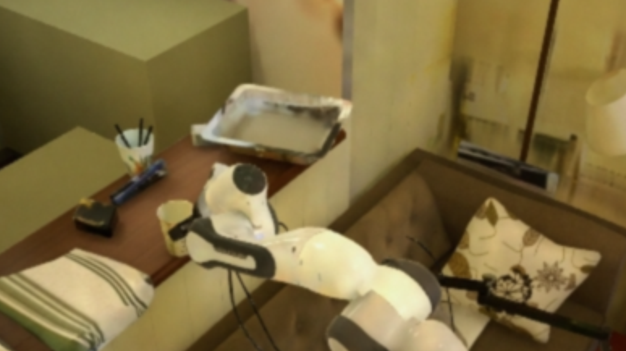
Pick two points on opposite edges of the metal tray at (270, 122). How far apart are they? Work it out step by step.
Actual size: about 35.1 cm
Edge pixels: (216, 114), (337, 134)
Size in the image = sqrt((337 - 216)^2 + (134 - 114)^2) = 123 px
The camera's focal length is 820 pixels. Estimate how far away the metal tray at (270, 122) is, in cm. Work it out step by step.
Depth = focal length * actual size / size in the image = 820 * 35.1 / 123 = 234.0 cm
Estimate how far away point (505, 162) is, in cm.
286.0
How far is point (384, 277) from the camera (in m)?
1.37
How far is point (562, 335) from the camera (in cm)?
263.4
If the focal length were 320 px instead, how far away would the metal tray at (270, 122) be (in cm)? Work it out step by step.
Depth = focal length * actual size / size in the image = 320 * 35.1 / 123 = 91.3 cm
